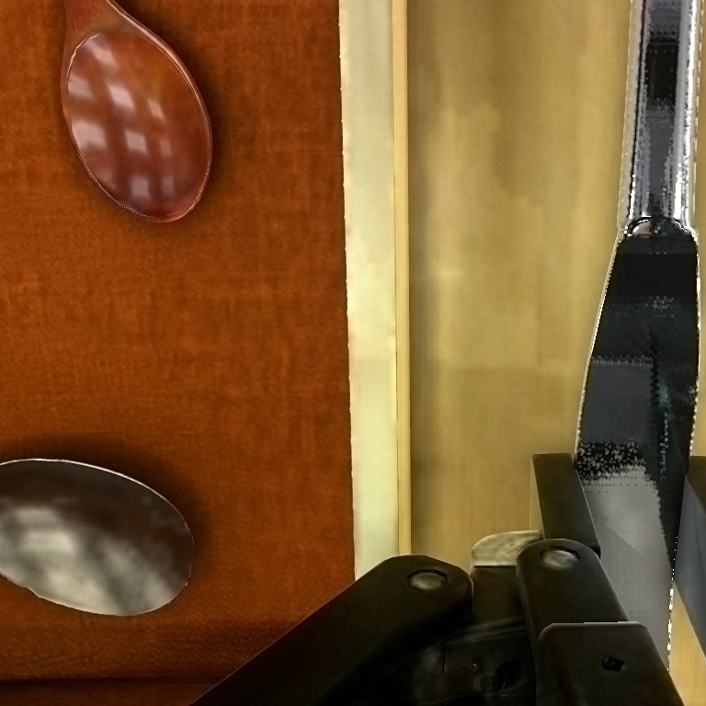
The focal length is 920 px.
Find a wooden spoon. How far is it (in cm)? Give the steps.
Pixel: (103, 84)
Opposite edges: (136, 20), (136, 216)
Apparent size = 216 - 20 = 196 px
True size ~ 5.8 cm
Depth = focal length * true size / apparent size = 920 * 5.8 / 196 = 27.2 cm
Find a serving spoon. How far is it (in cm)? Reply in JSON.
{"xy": [149, 545], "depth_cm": 32.8}
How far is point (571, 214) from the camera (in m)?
0.181
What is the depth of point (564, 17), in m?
0.170
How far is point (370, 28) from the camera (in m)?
0.138
